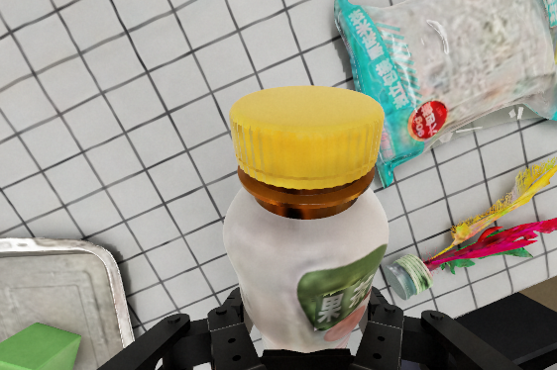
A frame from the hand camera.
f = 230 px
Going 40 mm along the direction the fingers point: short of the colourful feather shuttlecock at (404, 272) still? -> yes
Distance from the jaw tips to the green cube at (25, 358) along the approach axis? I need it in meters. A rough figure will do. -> 0.06 m or so.
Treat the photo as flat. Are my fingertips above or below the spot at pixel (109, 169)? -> The fingertips appear below the spot at pixel (109, 169) in the photo.
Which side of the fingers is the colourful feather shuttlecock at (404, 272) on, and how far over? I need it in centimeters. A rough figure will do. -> Maybe 10 cm to the right.
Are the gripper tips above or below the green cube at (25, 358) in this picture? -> In the picture, the gripper tips are above the green cube at (25, 358).
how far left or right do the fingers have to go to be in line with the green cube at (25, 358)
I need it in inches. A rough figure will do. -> 11 in to the left, more or less.
